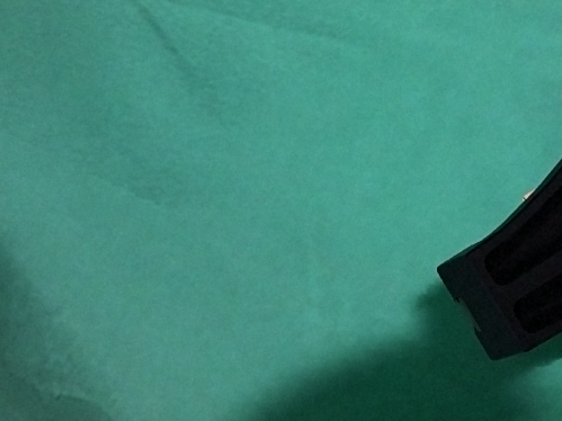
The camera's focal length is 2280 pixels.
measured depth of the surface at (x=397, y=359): 0.547 meters
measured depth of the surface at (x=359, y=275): 0.562 meters
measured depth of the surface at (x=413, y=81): 0.597 meters
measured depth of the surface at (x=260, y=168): 0.585 meters
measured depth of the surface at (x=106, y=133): 0.598 meters
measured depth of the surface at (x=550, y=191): 0.395 meters
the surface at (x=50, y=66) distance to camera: 0.614 meters
